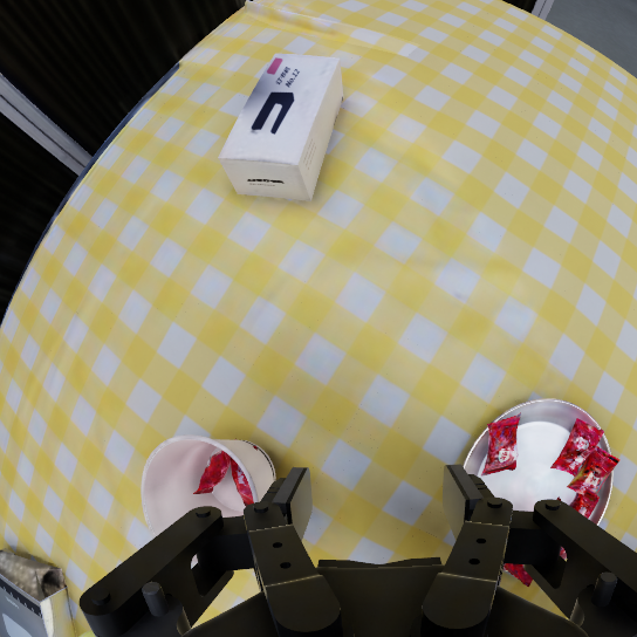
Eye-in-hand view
(1) Along the approach direction, how far must the gripper still advance to reach the small white box near x=271, y=128?
Solution: 9.7 cm or so.
(2) Is the red wrapped candy near x=500, y=458 within a radius of 7 cm around the gripper fingertips?
Solution: No
(3) In the gripper's frame of reference, is the small white box near x=271, y=128 up or down from the jaws' axis, and how much?
Solution: Around 22.2 cm up, I think.
(4) where's the grey box near x=29, y=595 from the tool tip, lateral vertical and depth
Solution: It's 34.0 cm to the left, 17.3 cm down and 2.3 cm forward.
(5) Need depth of the spot at pixel x=2, y=351 from the camera.
Solution: Maybe 25.4 cm.
(6) Would a move to the left bring the gripper in line with the small white box near x=271, y=128?
Solution: Yes
